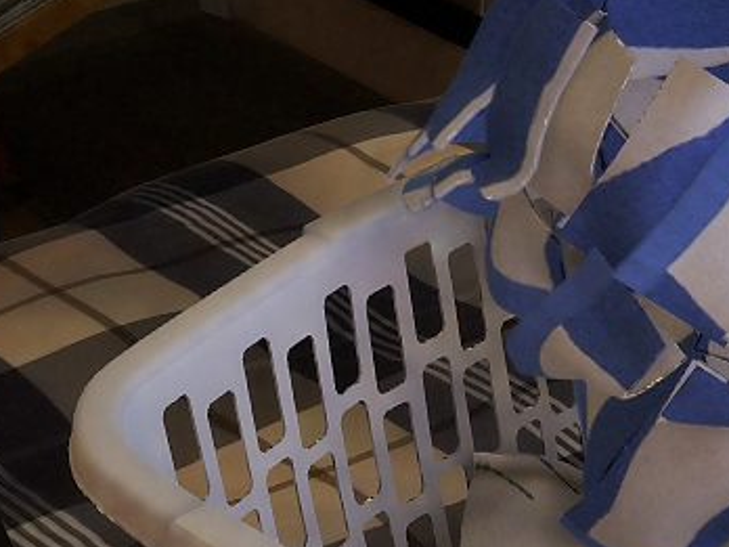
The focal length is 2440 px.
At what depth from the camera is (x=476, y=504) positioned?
1.418 meters

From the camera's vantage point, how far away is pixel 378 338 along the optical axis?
1.728 m

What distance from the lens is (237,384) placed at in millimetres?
1286

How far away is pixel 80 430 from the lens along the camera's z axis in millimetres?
1174

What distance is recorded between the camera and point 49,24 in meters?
2.103

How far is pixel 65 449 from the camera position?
63.25 inches
